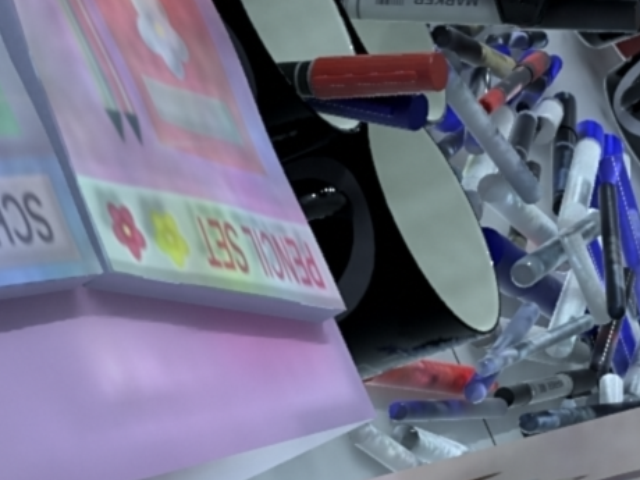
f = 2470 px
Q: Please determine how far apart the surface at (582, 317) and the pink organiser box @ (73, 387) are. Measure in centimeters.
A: About 64.5 centimeters
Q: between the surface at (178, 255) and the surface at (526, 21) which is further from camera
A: The surface at (526, 21)
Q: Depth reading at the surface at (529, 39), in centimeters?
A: About 144.6 centimeters
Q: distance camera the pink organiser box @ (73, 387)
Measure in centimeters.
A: About 56.5 centimeters
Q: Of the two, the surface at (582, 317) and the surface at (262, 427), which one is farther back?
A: The surface at (582, 317)
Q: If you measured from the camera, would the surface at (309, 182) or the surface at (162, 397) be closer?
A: The surface at (162, 397)
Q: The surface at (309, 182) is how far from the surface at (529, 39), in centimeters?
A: About 61.6 centimeters
